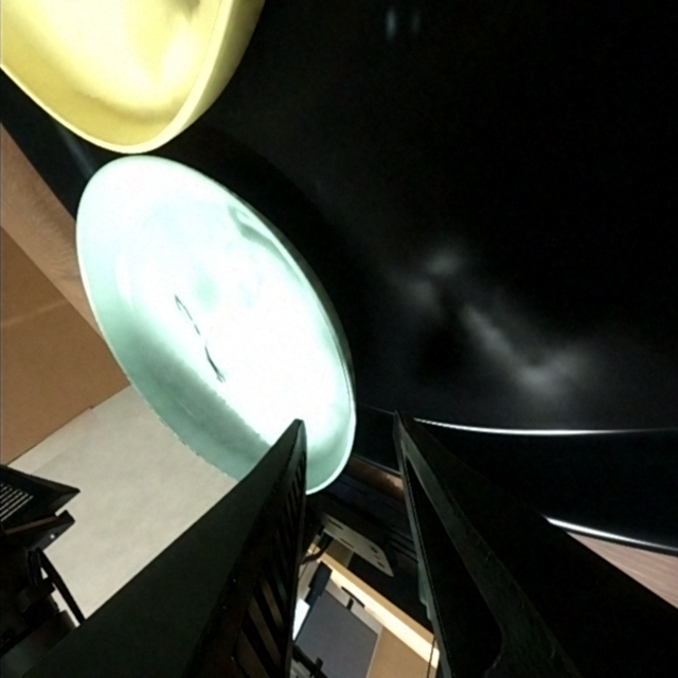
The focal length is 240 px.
Prompt: Are your fingers closer to the spot at pixel (x=394, y=232) or the pale green dirty plate at (x=146, y=265)? Reply in plain English.
Response: Checking the spot at pixel (x=394, y=232) against the pale green dirty plate at (x=146, y=265), the one nearer my gripper is the spot at pixel (x=394, y=232).

Prompt: up or down, gripper frame, gripper line to the spot at pixel (x=358, y=315), how far
Reply in plain English.
Response: The TCP, moving up or down in the tool frame to center on the spot at pixel (x=358, y=315), needs to go 39mm up.

Prompt: What's the horizontal offset of the spot at pixel (x=358, y=315) from the tool tip in this view? Reply in plain English.
Response: The left/right gap between the gripper fingers and the spot at pixel (x=358, y=315) measures 4mm to the right.

Prompt: Is the spot at pixel (x=255, y=395) positioned to the left or right of the gripper in this frame? Reply in plain English.
Response: Compared with the jaws, the spot at pixel (x=255, y=395) is off to the left.

